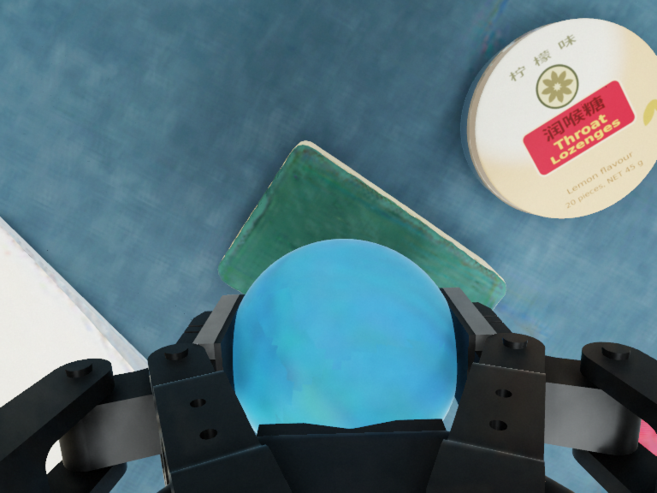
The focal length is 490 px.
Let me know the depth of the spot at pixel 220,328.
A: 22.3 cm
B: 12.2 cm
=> B
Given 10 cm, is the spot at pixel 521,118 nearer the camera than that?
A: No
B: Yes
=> A
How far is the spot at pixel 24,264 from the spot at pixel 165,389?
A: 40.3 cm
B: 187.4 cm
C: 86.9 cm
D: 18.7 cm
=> D
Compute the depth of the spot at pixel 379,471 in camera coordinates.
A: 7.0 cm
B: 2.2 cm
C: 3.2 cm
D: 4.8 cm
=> A
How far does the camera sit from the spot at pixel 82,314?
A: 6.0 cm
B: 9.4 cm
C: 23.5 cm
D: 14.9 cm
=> C
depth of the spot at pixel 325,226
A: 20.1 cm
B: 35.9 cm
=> A
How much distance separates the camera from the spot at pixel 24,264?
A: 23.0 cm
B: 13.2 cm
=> A
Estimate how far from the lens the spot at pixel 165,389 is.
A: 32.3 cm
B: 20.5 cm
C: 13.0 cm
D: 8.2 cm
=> D
